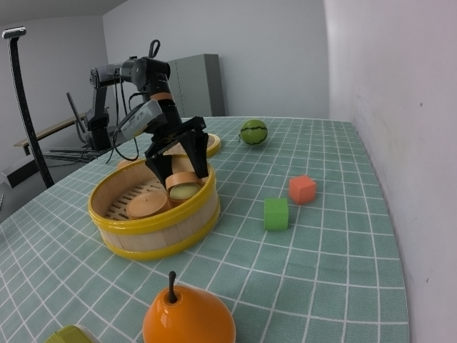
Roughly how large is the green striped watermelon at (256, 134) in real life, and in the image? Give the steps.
Actual size ≈ 7.4 cm
Opposite edges: (243, 123), (264, 141)
Size in the image = √((264 − 243)² + (141 − 123)²) = 28 px
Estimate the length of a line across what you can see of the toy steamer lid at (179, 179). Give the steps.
Actual size ≈ 5.2 cm
Opposite edges: (165, 182), (197, 177)
Size in the image = √((197 − 165)² + (182 − 177)²) = 32 px
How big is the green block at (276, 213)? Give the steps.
Actual size ≈ 4.5 cm
Opposite edges: (276, 198), (276, 229)
Size in the image = 229 − 198 = 31 px
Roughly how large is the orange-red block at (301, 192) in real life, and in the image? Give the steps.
Actual size ≈ 4.9 cm
Opposite edges: (301, 204), (303, 175)
Size in the image = √((303 − 301)² + (204 − 175)²) = 29 px
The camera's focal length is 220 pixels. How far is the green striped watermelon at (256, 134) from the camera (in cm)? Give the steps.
Distance from the camera = focal length × actual size / size in the image = 220 × 7.4 / 28 = 58.1 cm
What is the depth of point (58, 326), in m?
0.156
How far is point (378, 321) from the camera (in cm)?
14.3
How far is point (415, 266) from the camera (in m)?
0.170
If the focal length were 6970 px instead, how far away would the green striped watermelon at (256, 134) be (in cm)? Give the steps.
Distance from the camera = focal length × actual size / size in the image = 6970 × 7.4 / 28 = 1842.1 cm
